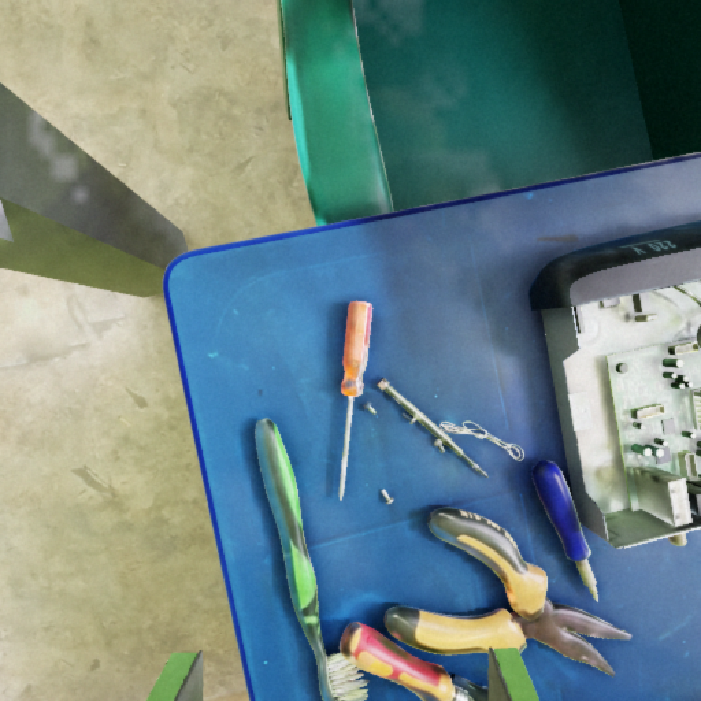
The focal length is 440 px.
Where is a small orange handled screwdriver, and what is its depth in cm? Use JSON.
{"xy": [352, 356], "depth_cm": 26.6}
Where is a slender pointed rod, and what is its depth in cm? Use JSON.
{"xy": [444, 436], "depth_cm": 28.3}
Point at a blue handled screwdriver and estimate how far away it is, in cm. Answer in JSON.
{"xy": [557, 514], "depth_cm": 28.2}
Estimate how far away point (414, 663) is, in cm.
27.7
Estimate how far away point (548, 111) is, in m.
0.566
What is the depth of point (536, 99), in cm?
56.4
